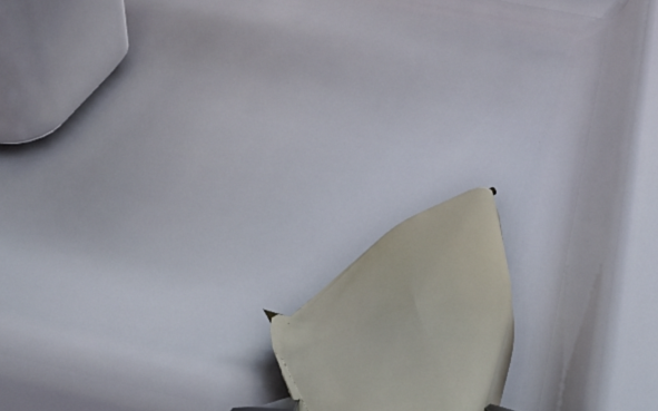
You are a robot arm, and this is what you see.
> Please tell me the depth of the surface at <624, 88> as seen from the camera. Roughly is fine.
12 in
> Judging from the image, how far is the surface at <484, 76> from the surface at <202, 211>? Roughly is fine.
4 in
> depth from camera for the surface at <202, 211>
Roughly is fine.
12 in
